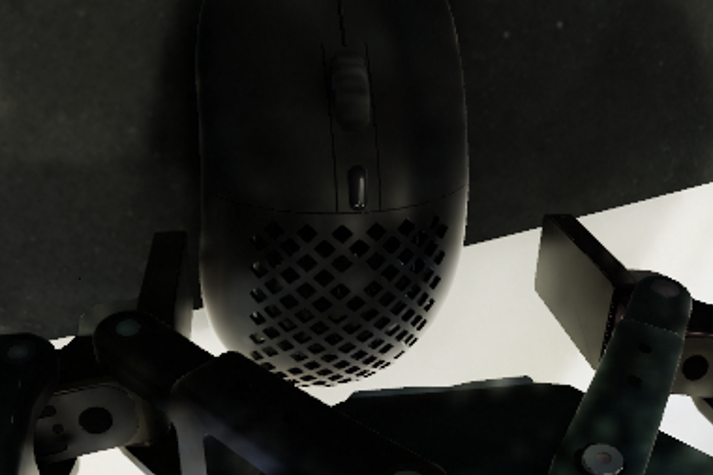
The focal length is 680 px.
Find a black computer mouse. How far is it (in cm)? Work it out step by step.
Position in the image: (366, 224)
Edge pixels: (201, 175), (469, 170)
Size in the image = √((469 - 201)² + (175 - 170)²) = 268 px
Physical size ≈ 6.1 cm
Distance from the camera = focal length · physical size / size in the image = 680 · 6.1 / 268 = 15.5 cm
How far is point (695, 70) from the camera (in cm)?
17.3
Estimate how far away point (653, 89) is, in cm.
17.4
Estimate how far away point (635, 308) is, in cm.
11.1
